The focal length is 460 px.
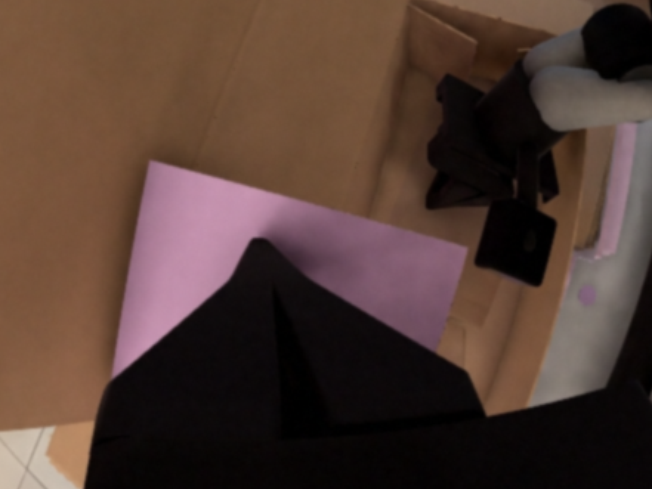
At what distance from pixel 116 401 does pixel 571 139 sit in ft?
1.169

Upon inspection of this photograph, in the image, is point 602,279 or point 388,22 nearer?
point 388,22

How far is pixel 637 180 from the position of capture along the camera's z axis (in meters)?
0.427

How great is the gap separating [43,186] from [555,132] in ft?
0.885

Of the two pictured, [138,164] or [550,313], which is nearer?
[138,164]

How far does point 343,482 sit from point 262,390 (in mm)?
13

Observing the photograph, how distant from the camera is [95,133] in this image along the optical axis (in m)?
0.114

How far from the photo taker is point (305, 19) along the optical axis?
19.4 cm

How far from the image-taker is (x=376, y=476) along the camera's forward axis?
41 mm

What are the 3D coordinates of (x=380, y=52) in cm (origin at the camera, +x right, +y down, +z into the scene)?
(4.0, -12.5, 28.3)

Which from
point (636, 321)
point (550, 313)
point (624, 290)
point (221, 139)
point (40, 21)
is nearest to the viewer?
point (40, 21)

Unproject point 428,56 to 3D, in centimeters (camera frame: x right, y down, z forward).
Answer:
(9.3, -15.7, 36.4)

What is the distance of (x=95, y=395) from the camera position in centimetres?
14.1

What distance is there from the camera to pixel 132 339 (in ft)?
0.456

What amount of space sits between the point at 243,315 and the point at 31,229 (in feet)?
0.252

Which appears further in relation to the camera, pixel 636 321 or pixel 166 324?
pixel 636 321

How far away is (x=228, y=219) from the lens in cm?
12.2

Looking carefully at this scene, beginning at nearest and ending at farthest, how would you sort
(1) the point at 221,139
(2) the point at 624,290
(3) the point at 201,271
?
(3) the point at 201,271, (1) the point at 221,139, (2) the point at 624,290

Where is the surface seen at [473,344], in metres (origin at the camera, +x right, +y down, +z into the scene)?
(0.126, 0.084, 0.367)

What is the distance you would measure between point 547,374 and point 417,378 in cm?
45.3

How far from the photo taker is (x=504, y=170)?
0.935 feet

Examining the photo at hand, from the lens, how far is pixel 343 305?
7.3cm
